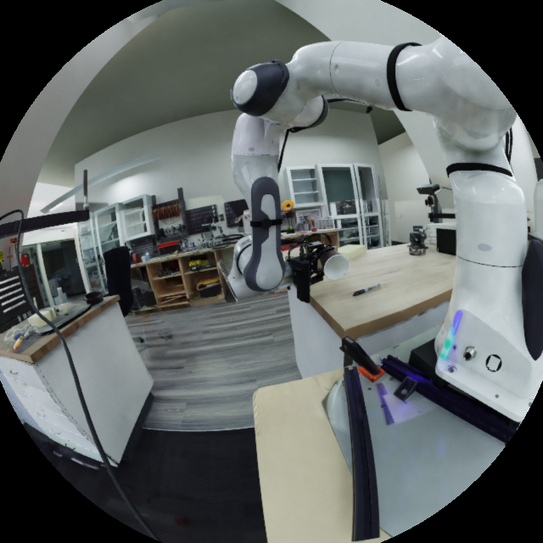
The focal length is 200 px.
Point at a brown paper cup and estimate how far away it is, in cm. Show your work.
Position in the image: (335, 265)
Edges: (330, 250), (340, 278)
Apparent size = √((340 - 330)² + (278 - 250)²) = 30 px
Physical size ≈ 9.6 cm
Distance from the camera = focal length × physical size / apparent size = 200 × 9.6 / 30 = 64.0 cm
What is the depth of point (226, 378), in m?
1.453
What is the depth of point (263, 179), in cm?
37.1
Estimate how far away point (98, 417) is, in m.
0.565
